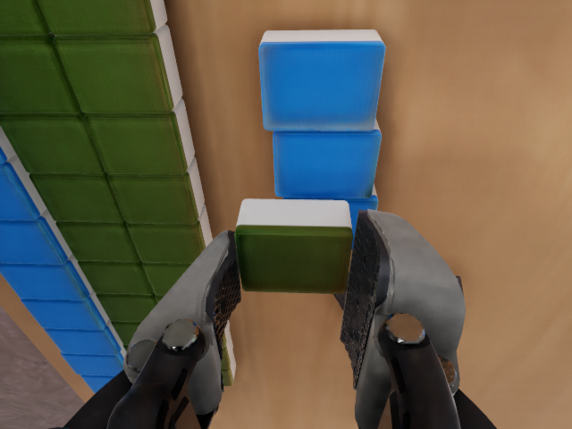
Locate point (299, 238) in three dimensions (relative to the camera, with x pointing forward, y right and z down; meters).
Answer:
(0.109, 0.004, 0.007)

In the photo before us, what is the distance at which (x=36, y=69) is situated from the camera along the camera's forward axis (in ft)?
0.433

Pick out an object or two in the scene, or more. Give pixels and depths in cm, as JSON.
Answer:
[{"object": "blue row tile", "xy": [296, 76], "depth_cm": 12.6}]

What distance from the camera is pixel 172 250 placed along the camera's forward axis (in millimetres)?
190

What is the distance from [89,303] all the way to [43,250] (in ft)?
0.156

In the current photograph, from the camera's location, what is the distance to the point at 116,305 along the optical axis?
223mm

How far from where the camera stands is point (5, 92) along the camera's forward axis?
138 mm

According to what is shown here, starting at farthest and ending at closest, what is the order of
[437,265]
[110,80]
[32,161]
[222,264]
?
[32,161] → [110,80] → [222,264] → [437,265]

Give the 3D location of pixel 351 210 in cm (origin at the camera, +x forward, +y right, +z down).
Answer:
(16.3, 3.0, -0.2)

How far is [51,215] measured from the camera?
0.585 ft

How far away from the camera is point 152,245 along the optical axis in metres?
0.188

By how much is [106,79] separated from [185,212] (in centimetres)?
6.5

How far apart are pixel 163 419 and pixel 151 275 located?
150 mm

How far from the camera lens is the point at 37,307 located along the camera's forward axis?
223 millimetres

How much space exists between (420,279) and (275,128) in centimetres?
8.3

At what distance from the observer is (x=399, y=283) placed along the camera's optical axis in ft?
0.268

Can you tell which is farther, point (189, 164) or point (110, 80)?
point (189, 164)

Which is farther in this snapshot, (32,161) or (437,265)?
(32,161)
